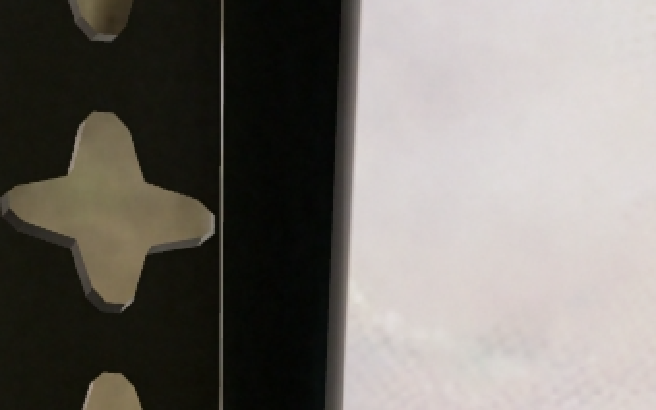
- how far apart point (20, 401) and the black plastic crate at (250, 343)
[cm] A rough figure will do.
- 7 cm
- how far apart point (209, 93) and point (12, 380)
[cm] A rough figure will do.
- 3 cm
- how far apart point (163, 180) and point (134, 51)
[cm] A rough figure will do.
- 1 cm
- how far apart point (306, 292) and point (111, 366)
[cm] A rough figure will do.
- 7 cm
